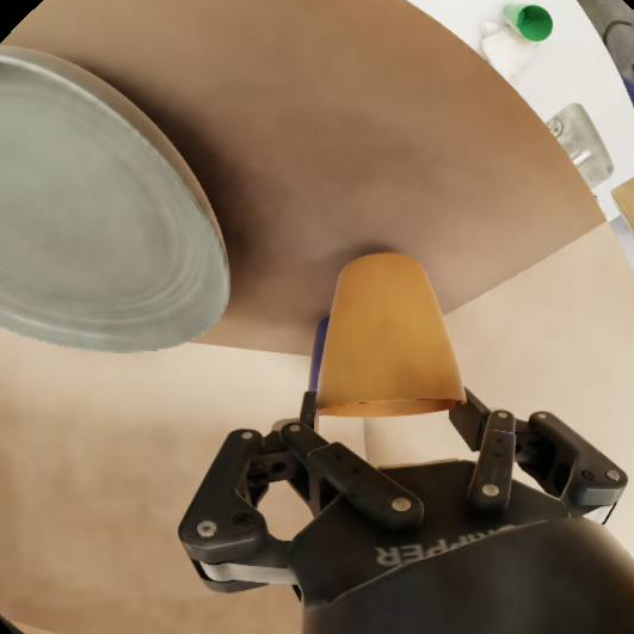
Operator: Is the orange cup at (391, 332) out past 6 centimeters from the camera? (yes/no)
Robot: Yes
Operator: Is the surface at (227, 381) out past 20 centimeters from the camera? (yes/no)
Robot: Yes
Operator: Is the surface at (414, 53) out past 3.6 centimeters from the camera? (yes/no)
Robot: Yes
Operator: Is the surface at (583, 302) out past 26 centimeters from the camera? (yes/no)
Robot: No
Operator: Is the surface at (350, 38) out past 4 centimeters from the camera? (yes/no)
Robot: Yes
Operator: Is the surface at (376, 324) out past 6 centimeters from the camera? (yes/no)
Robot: Yes
